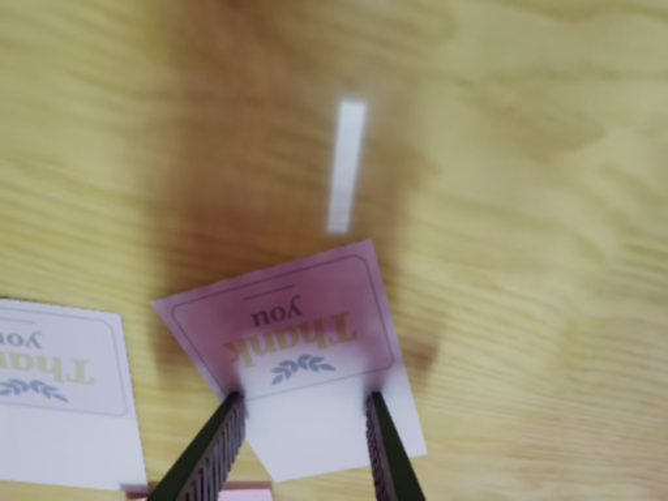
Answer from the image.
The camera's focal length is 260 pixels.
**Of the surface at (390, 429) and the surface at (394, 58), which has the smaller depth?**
surface at (394, 58)

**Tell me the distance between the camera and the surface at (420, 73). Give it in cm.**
8

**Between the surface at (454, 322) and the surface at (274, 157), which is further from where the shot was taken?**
surface at (454, 322)

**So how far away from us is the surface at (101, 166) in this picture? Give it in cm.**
9

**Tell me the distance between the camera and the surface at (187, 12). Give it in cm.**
7

